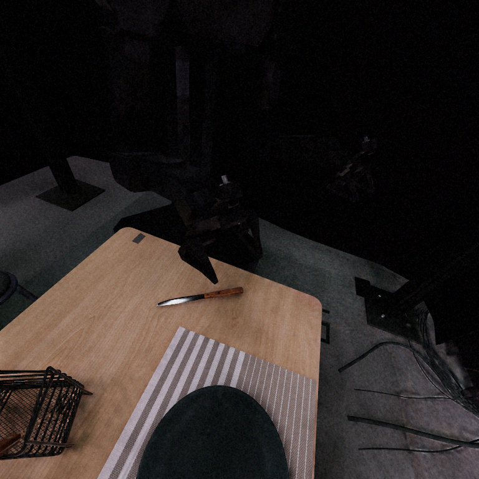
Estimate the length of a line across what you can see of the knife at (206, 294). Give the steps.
Actual size ~ 19.9 cm
Edge pixels: (158, 303), (243, 289)
Apparent size = sqrt((243 - 158)**2 + (303 - 289)**2) = 86 px
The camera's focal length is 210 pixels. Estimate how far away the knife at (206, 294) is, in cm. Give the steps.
Depth = focal length * actual size / apparent size = 210 * 19.9 / 86 = 48.6 cm
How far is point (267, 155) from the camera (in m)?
0.77
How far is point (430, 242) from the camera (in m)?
1.10
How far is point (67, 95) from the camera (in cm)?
131.9
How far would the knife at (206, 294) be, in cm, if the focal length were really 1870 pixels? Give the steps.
Depth = focal length * actual size / apparent size = 1870 * 19.9 / 86 = 432.7 cm
